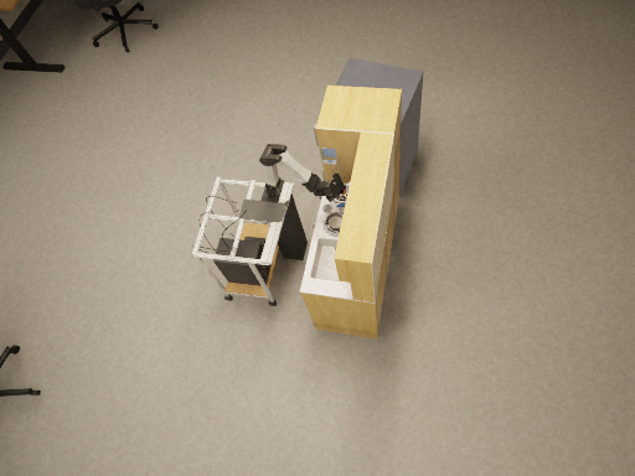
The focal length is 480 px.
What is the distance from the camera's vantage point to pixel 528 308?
9.448 ft

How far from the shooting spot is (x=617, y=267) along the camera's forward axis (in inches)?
115.25

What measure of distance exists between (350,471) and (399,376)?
0.581m

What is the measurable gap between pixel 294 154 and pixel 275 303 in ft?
4.007

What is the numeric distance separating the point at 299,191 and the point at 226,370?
4.411 ft

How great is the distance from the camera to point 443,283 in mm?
3026

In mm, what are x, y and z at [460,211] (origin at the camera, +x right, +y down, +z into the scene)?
(966, -180, 3253)

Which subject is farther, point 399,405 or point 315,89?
point 315,89

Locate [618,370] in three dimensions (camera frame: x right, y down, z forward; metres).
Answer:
(1.654, 0.726, 2.652)

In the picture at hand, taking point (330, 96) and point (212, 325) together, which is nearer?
point (330, 96)

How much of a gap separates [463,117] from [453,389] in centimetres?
201.8

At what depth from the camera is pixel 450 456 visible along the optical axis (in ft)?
8.392

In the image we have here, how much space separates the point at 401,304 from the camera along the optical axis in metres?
2.997

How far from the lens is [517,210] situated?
10.500 ft

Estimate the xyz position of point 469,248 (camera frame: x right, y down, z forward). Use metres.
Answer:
(0.981, 0.068, 3.115)

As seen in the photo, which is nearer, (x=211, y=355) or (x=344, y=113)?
(x=344, y=113)

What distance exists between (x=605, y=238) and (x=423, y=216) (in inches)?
44.35

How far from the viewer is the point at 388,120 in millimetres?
2335

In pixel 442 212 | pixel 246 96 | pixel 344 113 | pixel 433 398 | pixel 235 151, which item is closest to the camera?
pixel 344 113

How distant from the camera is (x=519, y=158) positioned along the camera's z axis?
133.60 inches

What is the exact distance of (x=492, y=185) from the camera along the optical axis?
331.6 centimetres

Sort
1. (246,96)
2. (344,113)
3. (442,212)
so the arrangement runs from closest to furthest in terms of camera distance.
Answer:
(344,113) → (442,212) → (246,96)

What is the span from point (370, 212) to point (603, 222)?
1869mm
